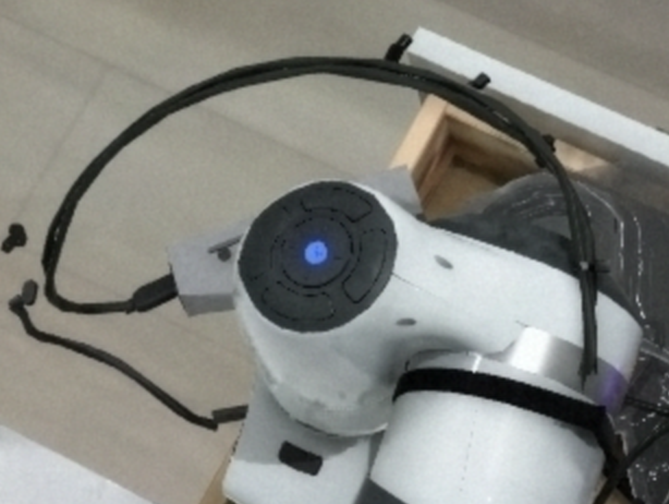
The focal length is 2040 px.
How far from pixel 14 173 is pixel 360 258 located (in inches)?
58.65

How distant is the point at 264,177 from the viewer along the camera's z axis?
2242 mm

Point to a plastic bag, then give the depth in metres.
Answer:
(652, 230), 1.262 metres

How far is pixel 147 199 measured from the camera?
88.75 inches

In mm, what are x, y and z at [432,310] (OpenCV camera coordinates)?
(41, 25, 853)

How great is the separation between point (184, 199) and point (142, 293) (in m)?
1.198

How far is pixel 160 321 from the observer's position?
2.206m

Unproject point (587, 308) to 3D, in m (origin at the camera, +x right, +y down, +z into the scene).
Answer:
(0.108, 0.024, 0.866)

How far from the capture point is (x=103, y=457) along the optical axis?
7.107ft

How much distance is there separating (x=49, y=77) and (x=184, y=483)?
500 mm

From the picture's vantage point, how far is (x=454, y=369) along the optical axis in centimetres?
86.3

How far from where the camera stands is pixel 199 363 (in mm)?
2184

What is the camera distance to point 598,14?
224.6 centimetres

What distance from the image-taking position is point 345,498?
968 millimetres
